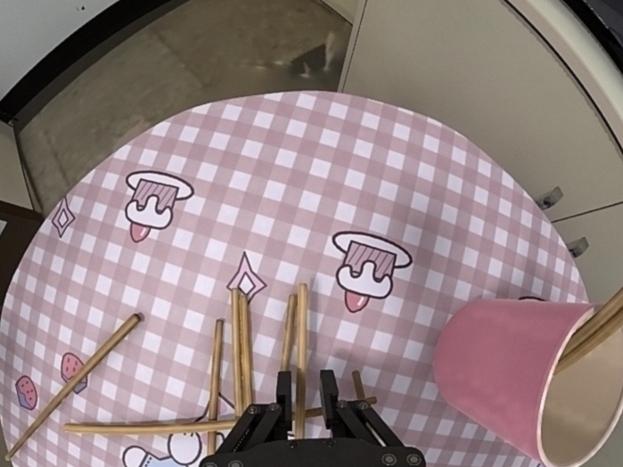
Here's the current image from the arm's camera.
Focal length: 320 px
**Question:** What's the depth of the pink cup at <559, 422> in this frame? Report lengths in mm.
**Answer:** 131 mm or so.

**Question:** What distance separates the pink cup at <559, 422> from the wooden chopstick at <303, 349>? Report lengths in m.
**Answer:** Around 0.171 m.

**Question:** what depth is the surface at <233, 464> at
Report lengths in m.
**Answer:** I'd estimate 0.097 m.

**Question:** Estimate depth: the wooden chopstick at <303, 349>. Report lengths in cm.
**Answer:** About 17.4 cm from the camera.

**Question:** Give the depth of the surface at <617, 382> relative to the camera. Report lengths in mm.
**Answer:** Maybe 108 mm.

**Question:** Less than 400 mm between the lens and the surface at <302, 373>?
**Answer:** Yes

